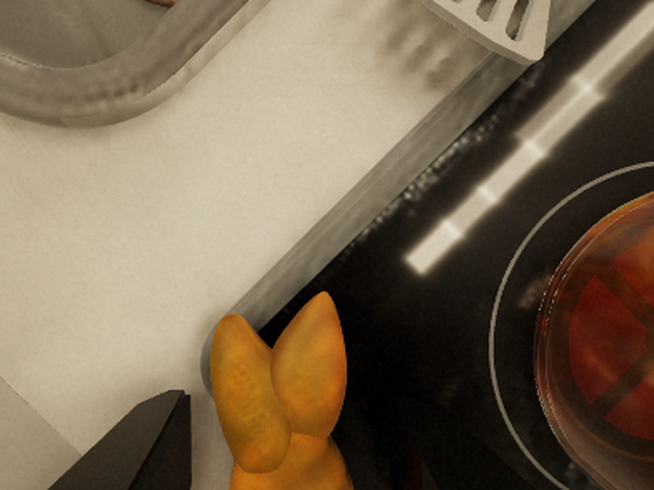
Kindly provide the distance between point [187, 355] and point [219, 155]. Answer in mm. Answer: 53 mm
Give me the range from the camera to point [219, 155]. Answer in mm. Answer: 78 mm
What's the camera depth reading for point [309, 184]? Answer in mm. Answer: 83 mm
